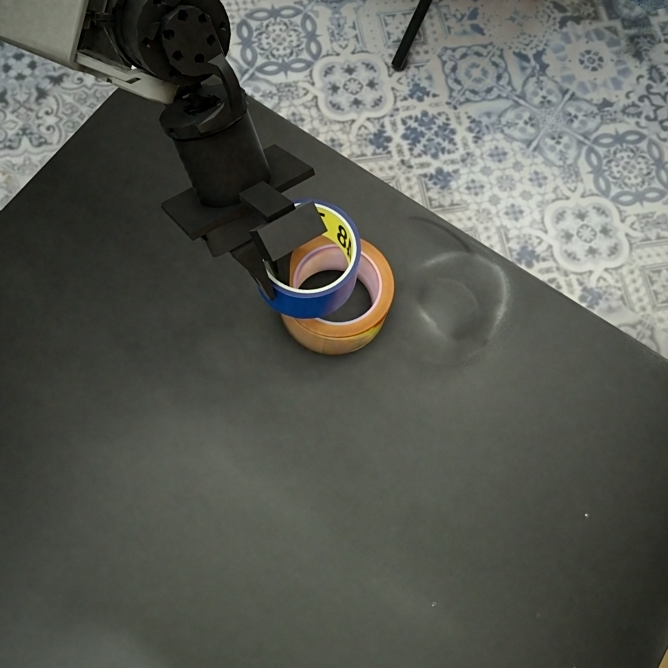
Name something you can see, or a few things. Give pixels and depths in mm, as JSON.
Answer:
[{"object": "orange tape roll", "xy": [331, 332], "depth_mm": 690}]

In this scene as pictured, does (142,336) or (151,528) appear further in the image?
(142,336)

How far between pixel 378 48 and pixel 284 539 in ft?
4.37

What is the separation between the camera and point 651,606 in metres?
0.69

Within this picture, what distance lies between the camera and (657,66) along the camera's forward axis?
177.9 centimetres

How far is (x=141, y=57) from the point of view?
1.582 ft

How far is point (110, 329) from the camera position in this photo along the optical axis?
0.73m

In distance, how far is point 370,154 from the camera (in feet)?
5.38

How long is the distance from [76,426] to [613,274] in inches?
48.00

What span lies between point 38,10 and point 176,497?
1.311 ft

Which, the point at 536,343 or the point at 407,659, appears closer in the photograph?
the point at 407,659

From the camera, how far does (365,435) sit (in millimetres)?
718

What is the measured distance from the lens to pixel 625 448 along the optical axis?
0.73 m

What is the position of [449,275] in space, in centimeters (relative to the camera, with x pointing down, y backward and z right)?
(-5.8, -77.6, 11.4)

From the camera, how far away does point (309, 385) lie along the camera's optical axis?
72.9 cm

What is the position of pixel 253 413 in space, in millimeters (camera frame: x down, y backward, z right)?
(73, -716, -74)

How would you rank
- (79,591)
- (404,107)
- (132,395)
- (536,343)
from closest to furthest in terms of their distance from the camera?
(79,591)
(132,395)
(536,343)
(404,107)

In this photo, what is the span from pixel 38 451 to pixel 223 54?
0.39m
